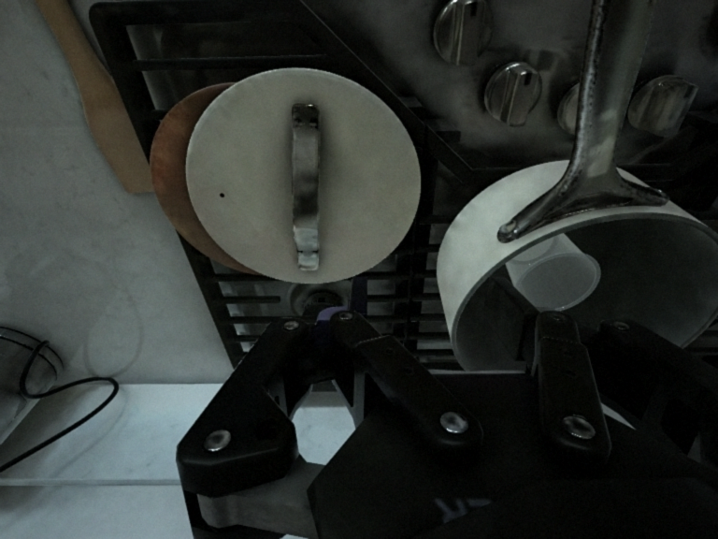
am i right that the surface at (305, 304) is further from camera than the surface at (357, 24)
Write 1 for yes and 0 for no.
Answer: 1
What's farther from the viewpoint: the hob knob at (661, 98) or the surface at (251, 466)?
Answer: hob knob at (661, 98)
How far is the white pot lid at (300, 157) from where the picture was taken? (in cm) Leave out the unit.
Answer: 27.1
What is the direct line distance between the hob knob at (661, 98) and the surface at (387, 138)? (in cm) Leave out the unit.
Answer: 22.7
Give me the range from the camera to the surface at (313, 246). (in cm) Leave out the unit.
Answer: 32.0
